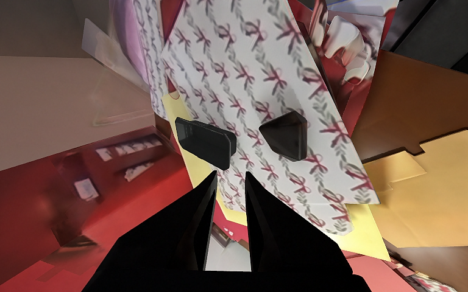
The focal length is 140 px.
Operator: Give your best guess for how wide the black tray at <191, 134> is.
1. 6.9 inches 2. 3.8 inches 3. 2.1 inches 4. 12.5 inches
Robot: 3
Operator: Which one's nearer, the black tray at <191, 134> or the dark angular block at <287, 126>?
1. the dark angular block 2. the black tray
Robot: 1
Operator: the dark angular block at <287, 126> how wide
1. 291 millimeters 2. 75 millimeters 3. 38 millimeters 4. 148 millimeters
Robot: 3
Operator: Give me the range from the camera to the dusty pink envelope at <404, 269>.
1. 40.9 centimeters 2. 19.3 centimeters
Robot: 2
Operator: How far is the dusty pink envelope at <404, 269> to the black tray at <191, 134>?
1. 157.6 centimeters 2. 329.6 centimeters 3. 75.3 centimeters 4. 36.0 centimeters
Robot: 4
